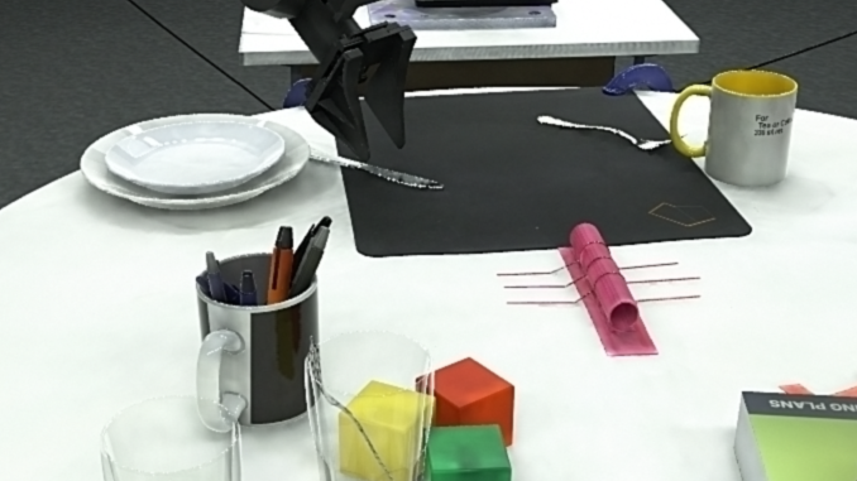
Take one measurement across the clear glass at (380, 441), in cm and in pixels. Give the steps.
Actual size ≈ 6.9 cm
Edge pixels: (313, 441), (426, 441)
Size in pixels = 426 - 313 = 113 px
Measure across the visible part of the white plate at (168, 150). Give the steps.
Actual size ≈ 18.6 cm
Edge pixels: (105, 157), (281, 157)
Size in pixels = 281 - 105 = 176 px
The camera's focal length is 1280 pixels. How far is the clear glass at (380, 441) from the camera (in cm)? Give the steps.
Depth = focal length · actual size / size in pixels = 1280 · 6.9 / 113 = 78.2 cm
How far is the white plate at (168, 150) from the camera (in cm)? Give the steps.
Depth = focal length · actual size / size in pixels = 1280 · 18.6 / 176 = 135.3 cm
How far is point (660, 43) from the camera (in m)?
1.680
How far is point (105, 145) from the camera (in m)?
1.394
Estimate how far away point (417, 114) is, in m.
1.513
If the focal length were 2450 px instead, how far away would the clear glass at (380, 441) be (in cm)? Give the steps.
Depth = focal length · actual size / size in pixels = 2450 · 6.9 / 113 = 149.6 cm
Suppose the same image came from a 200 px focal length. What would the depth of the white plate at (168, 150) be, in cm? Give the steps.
Depth = focal length · actual size / size in pixels = 200 · 18.6 / 176 = 21.1 cm
